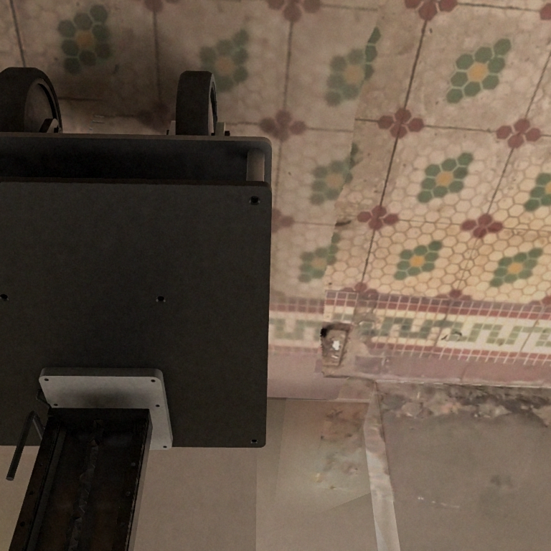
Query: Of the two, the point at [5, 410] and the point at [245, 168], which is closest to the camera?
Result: The point at [245, 168].
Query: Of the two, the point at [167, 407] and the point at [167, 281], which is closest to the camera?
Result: The point at [167, 281].
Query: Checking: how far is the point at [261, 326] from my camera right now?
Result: 82.5 centimetres.
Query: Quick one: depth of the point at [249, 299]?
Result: 79.0 centimetres.
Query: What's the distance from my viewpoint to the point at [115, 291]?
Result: 77.9 centimetres.
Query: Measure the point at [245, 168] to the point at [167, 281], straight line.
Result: 16.8 centimetres.
